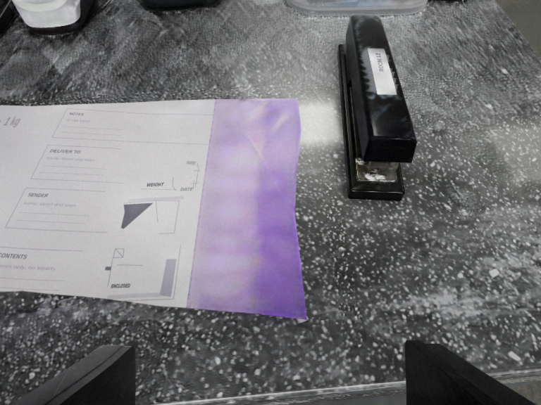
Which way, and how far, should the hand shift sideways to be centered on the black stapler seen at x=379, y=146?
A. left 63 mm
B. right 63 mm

B

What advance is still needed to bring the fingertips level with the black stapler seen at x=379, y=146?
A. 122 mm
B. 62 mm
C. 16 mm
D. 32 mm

A

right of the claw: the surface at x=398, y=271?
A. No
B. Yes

B

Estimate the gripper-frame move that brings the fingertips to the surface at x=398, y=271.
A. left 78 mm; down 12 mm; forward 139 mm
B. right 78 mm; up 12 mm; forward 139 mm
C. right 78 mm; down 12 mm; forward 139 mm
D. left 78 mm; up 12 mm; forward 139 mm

B

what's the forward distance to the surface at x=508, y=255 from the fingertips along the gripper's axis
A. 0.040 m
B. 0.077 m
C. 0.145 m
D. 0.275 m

C

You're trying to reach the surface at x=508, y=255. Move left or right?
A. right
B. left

A

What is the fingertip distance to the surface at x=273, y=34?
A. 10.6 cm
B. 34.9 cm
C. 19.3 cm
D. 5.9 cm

B

